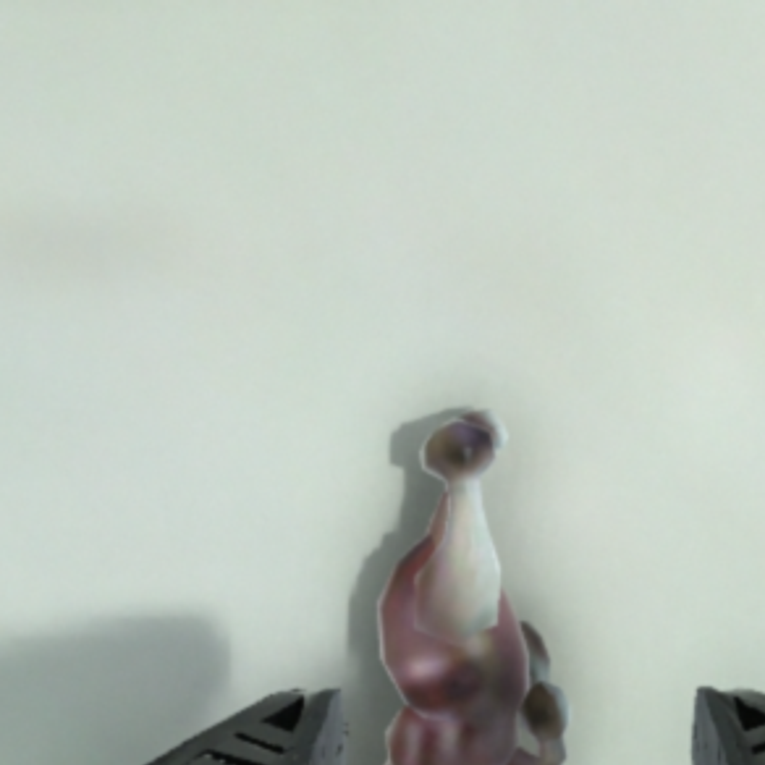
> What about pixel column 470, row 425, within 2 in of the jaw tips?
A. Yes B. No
A
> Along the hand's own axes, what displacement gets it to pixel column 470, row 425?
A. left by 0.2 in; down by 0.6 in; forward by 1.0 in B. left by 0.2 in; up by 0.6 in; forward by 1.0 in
B
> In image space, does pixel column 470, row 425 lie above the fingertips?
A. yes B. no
A
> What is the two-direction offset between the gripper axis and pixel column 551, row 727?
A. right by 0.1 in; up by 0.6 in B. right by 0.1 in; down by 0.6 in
B
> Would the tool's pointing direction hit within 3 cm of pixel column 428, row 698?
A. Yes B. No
A
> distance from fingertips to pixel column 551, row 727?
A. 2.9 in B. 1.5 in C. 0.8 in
C
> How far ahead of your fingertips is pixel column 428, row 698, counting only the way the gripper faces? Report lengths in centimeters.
1.4 cm
